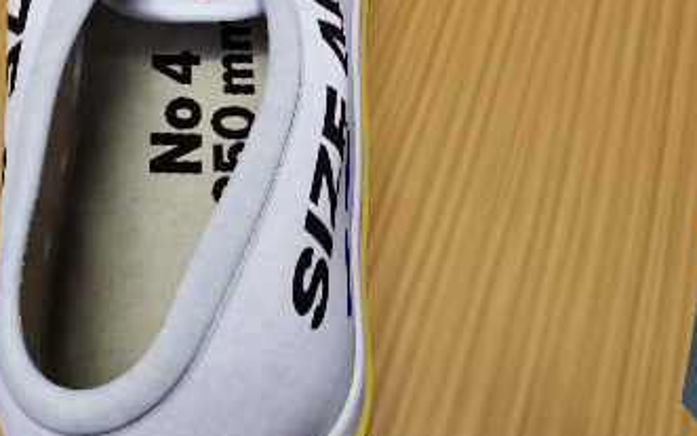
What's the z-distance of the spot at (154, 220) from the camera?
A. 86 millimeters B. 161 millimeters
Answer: B
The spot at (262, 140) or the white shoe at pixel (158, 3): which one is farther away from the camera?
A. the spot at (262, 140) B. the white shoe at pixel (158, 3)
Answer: B
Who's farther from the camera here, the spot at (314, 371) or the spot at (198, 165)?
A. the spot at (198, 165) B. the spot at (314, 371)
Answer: A
